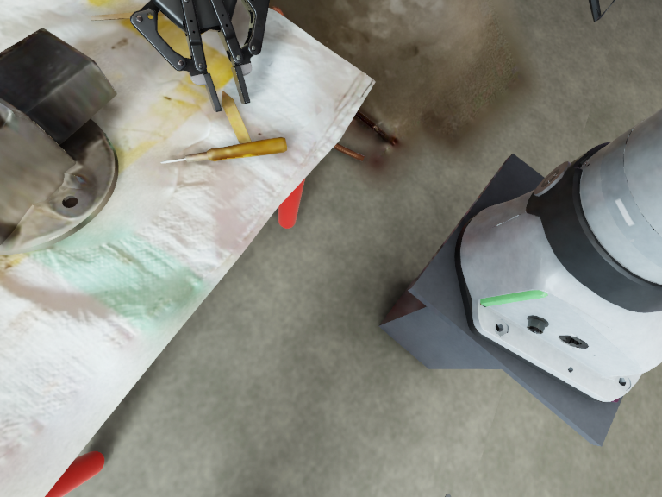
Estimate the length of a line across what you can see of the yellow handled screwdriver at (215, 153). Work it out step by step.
Actual size ≈ 13.2 cm
Endpoints: (162, 161), (286, 144)
Size in the image = √((286 − 162)² + (161 − 144)²) = 125 px
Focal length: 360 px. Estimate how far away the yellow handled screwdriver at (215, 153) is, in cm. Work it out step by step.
Depth = focal length × actual size ÷ size in the image = 360 × 13.2 ÷ 125 = 38.0 cm
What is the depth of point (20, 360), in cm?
30.7
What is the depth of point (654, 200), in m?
0.203
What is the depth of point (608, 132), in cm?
104.2
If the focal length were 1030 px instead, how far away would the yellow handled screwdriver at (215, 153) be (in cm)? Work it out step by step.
Depth = focal length × actual size ÷ size in the image = 1030 × 13.2 ÷ 125 = 108.8 cm
